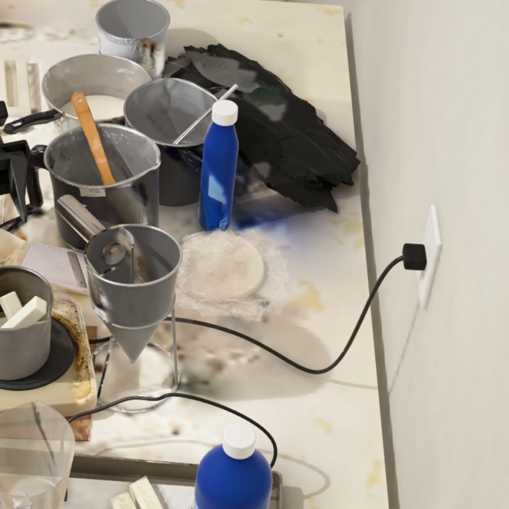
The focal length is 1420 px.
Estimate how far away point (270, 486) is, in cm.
169.5
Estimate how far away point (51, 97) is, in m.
2.429
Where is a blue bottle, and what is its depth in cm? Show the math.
Location: (216, 195)
Edges: (202, 164), (235, 167)
Span in pixels = sqrt((235 - 202)**2 + (167 - 164)**2) = 33 px
True span ~ 5.2 cm
Depth = focal length * true span / span in pixels = 1420 * 5.2 / 33 = 223.8 cm
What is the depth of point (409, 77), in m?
2.046
